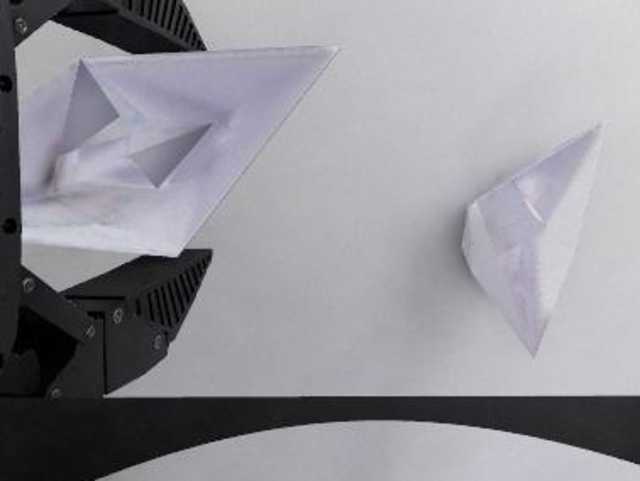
> Tell me the distance from the viewpoint to the pale lavender paper boat @ (97, 166).
The z-distance from the camera to the pale lavender paper boat @ (97, 166) is 168 millimetres.
> Is the point at (566, 176) nearer the camera than the point at (36, 287), or is it the reverse?
When the point at (566, 176) and the point at (36, 287) are compared by distance to the camera, the closer is the point at (36, 287).
> How far back from the lens is the point at (144, 237)?
The distance from the camera to the point at (144, 237) comes out to 189 millimetres.
> Can you tell how far the point at (180, 107) is from the camera?
The point at (180, 107) lies at roughly 201 millimetres from the camera.
